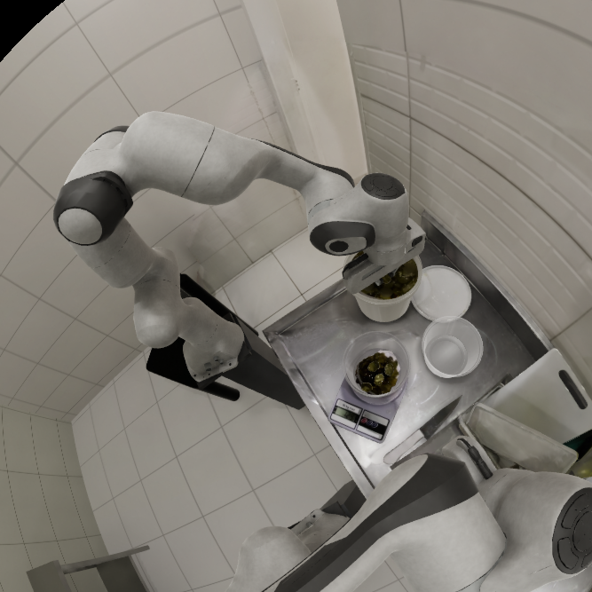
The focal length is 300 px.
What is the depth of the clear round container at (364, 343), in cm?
69.4
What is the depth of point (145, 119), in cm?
23.7
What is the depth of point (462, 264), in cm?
80.4
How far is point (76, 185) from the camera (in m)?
0.228
